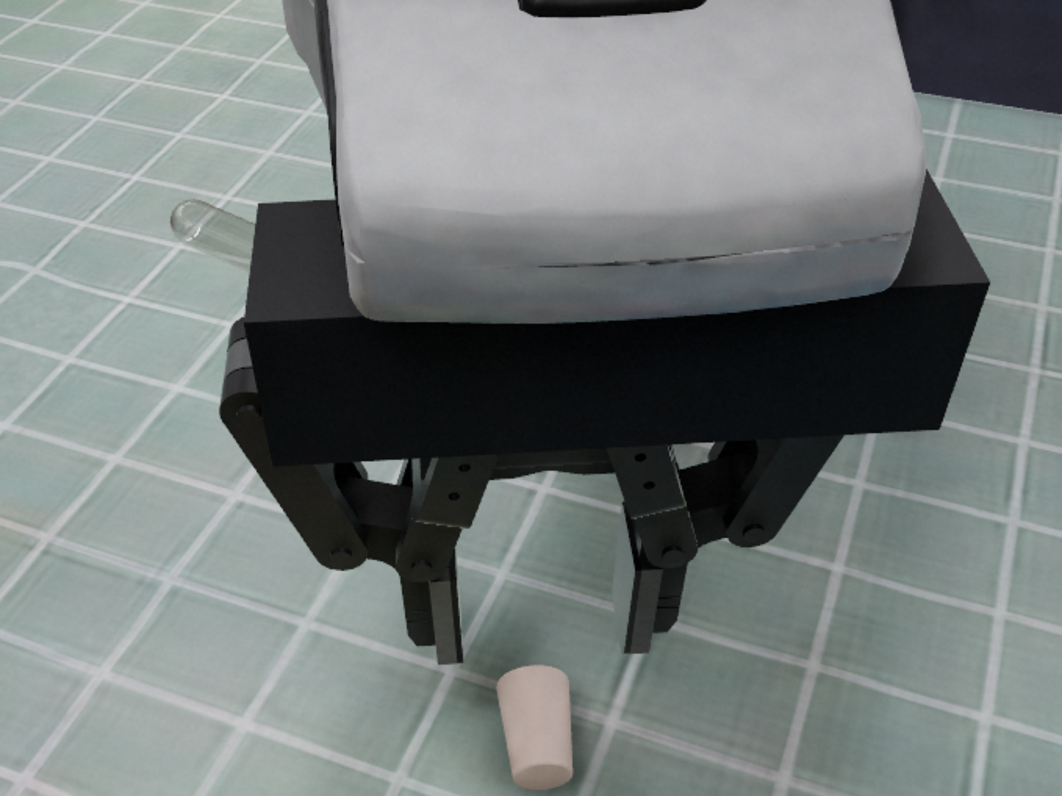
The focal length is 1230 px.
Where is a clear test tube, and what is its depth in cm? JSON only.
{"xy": [194, 225], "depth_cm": 48.7}
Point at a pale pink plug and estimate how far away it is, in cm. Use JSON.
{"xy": [548, 740], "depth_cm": 31.3}
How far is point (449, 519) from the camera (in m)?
0.27
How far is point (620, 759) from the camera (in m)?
0.33
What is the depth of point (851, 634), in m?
0.35
